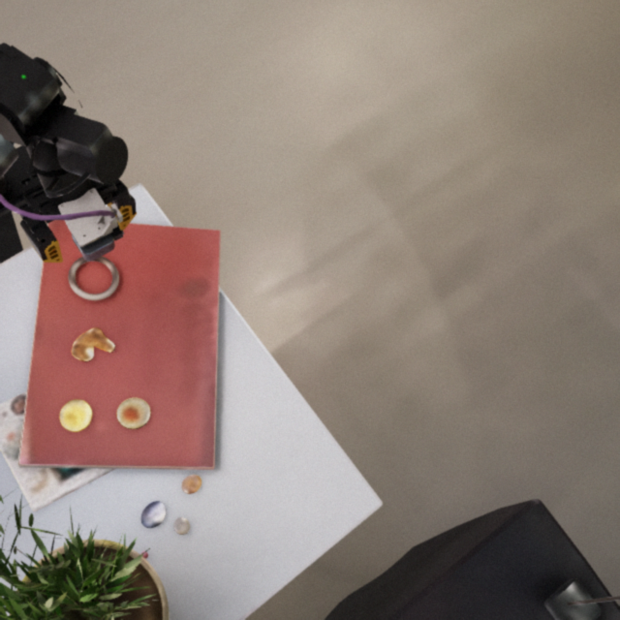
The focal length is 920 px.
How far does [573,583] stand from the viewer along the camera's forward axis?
4.322ft

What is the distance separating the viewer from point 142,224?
4.576ft

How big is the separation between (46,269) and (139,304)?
144 millimetres

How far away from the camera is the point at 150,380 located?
4.280 ft

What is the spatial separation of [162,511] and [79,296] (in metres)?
0.33

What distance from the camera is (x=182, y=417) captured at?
4.239ft

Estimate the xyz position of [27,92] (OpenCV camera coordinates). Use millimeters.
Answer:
(-313, -241, 1017)

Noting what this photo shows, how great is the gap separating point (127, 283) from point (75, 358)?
0.14 metres

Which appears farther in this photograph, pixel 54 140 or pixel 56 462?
pixel 56 462

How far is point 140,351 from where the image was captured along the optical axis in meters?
1.32

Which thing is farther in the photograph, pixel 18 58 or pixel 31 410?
pixel 31 410

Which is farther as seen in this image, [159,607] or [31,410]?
[31,410]

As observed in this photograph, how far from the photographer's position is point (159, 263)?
1.37 metres

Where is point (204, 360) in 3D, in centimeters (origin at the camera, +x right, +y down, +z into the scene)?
(-15.2, 7.4, 132.8)

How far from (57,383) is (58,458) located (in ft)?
0.35

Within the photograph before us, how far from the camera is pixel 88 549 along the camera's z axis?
100.0 cm

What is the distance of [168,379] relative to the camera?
4.295 feet
